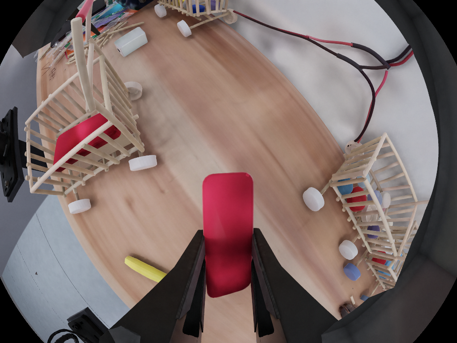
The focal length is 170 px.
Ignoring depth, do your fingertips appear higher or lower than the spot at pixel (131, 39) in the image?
The fingertips are lower in the image.

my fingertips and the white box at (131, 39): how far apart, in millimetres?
The gap is 302 mm.

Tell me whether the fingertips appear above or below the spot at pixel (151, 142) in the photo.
In the photo, the fingertips are below the spot at pixel (151, 142).

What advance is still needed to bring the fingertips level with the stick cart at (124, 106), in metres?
Roughly 0.092 m.

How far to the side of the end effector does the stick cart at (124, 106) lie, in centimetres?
Around 10.3 cm left.

